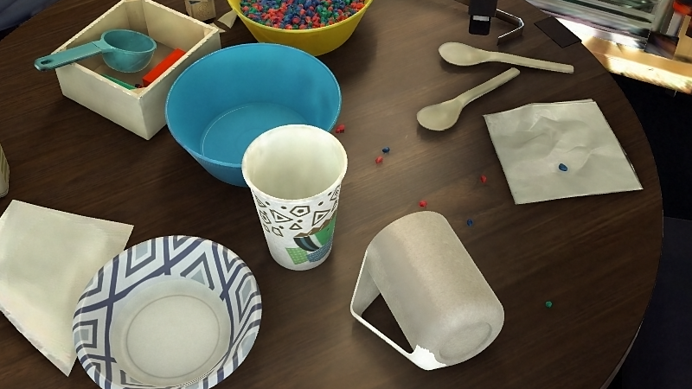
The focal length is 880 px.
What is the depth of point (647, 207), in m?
0.83
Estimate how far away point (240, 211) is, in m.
0.85
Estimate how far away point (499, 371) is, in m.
0.71
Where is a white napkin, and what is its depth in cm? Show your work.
Position in the image: (540, 150)
Opposite edges: (498, 157), (619, 142)
Size in pixels = √((619 − 498)² + (157 − 142)²) = 122 px
Real size ≈ 12.3 cm
Distance from the camera = focal length × real size / size in pixels = 880 × 12.3 / 122 = 88.7 cm
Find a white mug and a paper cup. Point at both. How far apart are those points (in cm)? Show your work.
White mug: pixel (424, 243), depth ≈ 71.5 cm
Paper cup: pixel (303, 211), depth ≈ 72.7 cm
Difference across the image ≈ 10.1 cm
Depth difference = 72.7 − 71.5 = 1.2 cm
Total distance = √(difference across the image² + depth difference²) = √(10.1² + 1.2²) = 10.2 cm
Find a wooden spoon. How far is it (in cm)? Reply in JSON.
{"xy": [456, 54], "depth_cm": 100.0}
